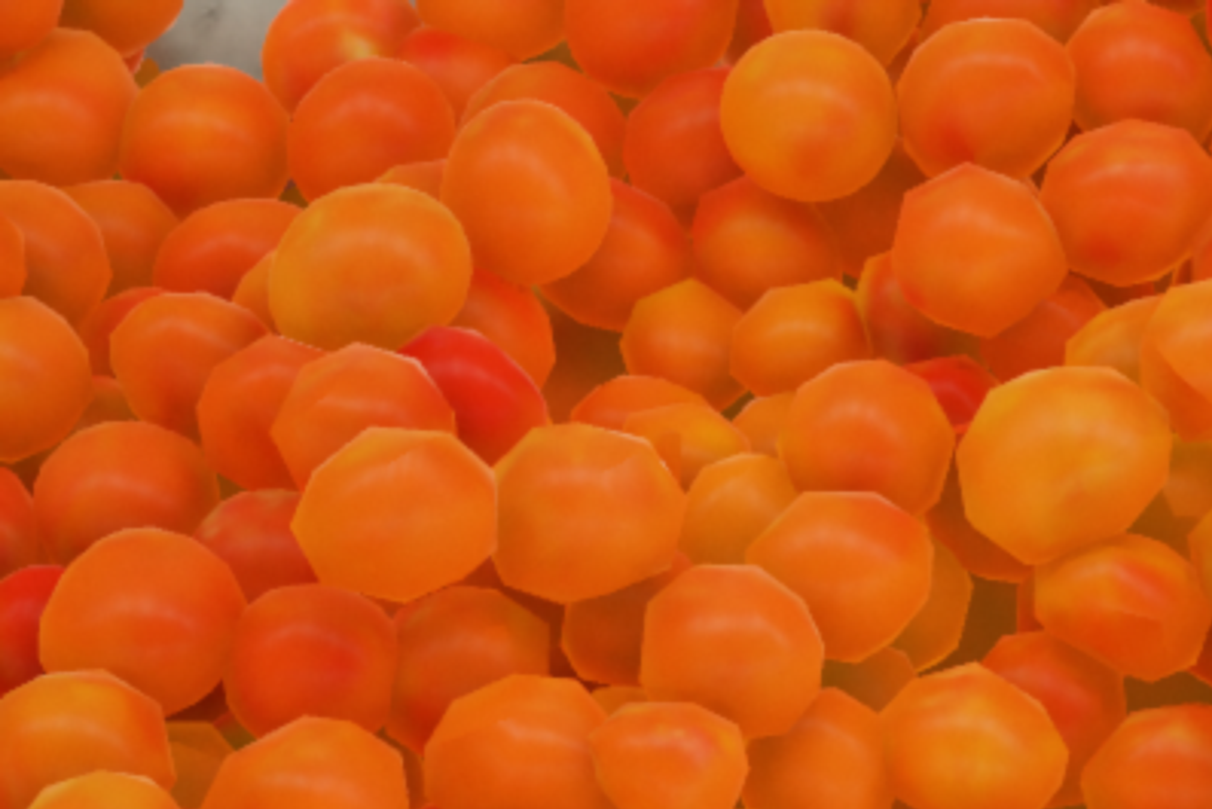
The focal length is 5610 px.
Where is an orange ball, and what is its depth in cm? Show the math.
Position in the image: (508, 181)
Edges: (486, 110), (568, 274)
Apparent size = √((568 - 486)² + (274 - 110)²) = 183 px
Actual size ≈ 3.0 cm
Distance = focal length × actual size / apparent size = 5610 × 3.0 / 183 = 92.0 cm
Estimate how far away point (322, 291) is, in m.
0.90
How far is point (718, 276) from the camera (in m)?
0.95
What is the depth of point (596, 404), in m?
0.93
